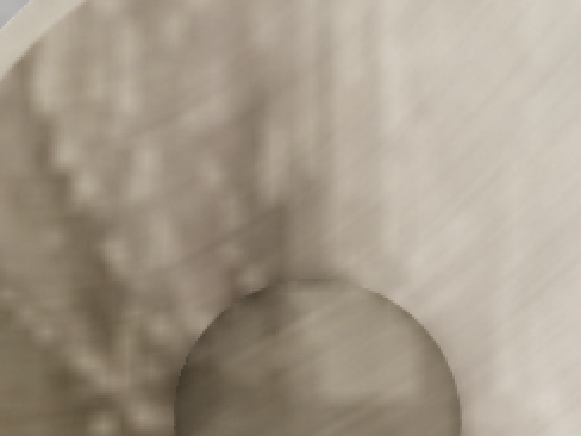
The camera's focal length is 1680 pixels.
Operator: Give the depth of pixel column 339, row 177 relative to the camera. Tell me briefly.
Robot: About 686 mm.
Operator: what is distance of pixel column 355, row 129 to the camera
Tell me briefly.
Robot: 672 mm from the camera.
Operator: So how far away from us is pixel column 132, row 129 in this picture? Tell me briefly.
Robot: Around 638 mm.
Operator: Pixel column 329, row 244 — depth? Answer in a sentence.
Robot: It's roughly 702 mm from the lens.
Operator: Depth reading at pixel column 184, row 306? Tell me briefly.
Robot: Somewhere near 689 mm.
Operator: How far back from the lens is pixel column 572, row 167? Tell me briefly.
Robot: About 642 mm from the camera.
Operator: Pixel column 572, row 167 from pixel column 184, row 306, distance? Tell me briefly.
Robot: Around 164 mm, point to point.
Operator: In this photo, does pixel column 44, row 320 lie less than 300 mm from the point the shot was taken from? Return a boolean.
Robot: False
